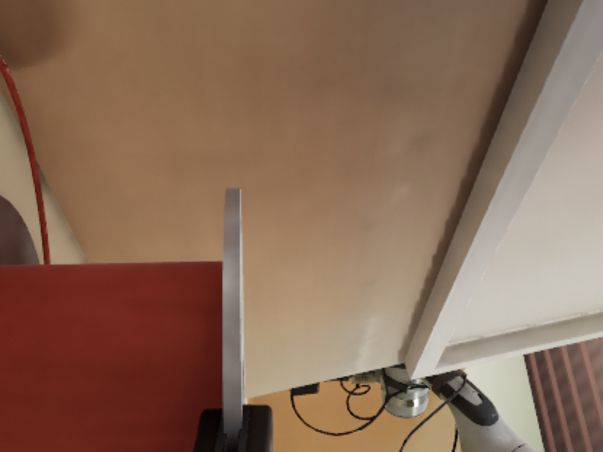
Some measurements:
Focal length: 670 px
1. Find out if the point at (544, 172) is farther than 80 centimetres from the camera
No.
2. Camera-wise, the point at (169, 217) or the point at (231, 441), which is closer?
Of the point at (231, 441) and the point at (169, 217), the one nearer the lens is the point at (231, 441).
3. The point at (456, 67) is how far from the camera (cm)?
The camera's distance to the point at (456, 67) comes out to 31.0 centimetres.
4. Depth reading at the point at (375, 268) (cm)?
The distance between the lens and the point at (375, 268) is 47.4 centimetres.
